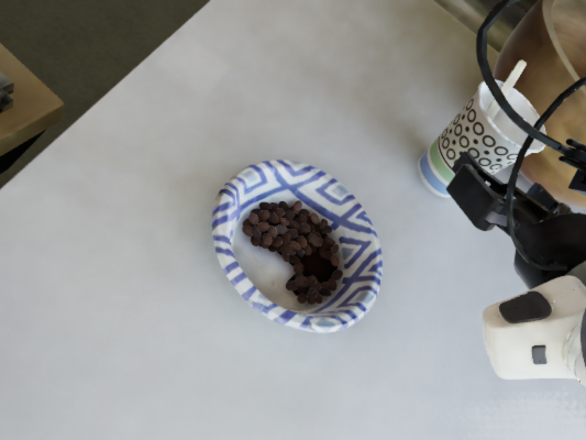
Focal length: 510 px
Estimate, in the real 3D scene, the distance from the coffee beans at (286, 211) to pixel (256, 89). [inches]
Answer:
5.7 inches
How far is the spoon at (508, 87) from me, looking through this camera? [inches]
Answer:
20.6 inches
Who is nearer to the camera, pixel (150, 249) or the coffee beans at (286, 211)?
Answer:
Pixel (150, 249)
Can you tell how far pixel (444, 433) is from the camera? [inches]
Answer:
16.9 inches
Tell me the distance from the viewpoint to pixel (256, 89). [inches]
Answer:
20.6 inches
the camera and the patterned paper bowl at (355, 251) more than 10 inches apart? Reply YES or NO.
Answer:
YES
